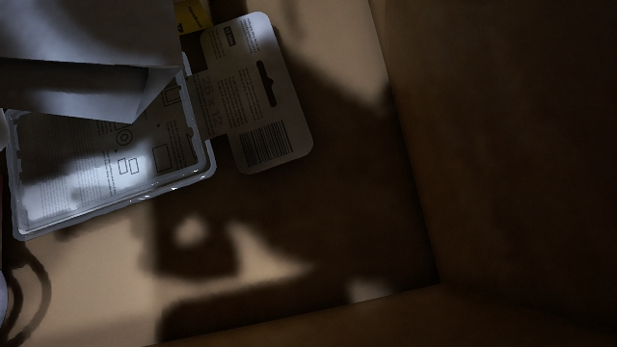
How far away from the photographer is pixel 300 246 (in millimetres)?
211

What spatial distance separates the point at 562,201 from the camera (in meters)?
0.08

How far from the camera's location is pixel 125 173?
0.21 m

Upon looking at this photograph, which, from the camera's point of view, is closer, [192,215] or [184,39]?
[192,215]

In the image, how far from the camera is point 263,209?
0.716ft

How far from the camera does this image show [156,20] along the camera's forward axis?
0.15 metres

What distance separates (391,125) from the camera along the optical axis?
0.22 meters

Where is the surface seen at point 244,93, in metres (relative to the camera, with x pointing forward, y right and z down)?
(0.215, -0.037, -0.046)

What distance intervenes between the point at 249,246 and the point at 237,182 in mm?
38

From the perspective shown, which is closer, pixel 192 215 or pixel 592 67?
pixel 592 67

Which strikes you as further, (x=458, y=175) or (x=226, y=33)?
(x=226, y=33)

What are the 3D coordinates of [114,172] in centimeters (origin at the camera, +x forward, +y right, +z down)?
(20.9, -10.9, -0.1)

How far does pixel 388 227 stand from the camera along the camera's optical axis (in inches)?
8.21

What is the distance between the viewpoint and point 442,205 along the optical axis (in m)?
0.17

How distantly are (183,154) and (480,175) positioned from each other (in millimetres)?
155

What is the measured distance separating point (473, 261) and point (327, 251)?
3.44 inches

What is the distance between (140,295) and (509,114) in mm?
210
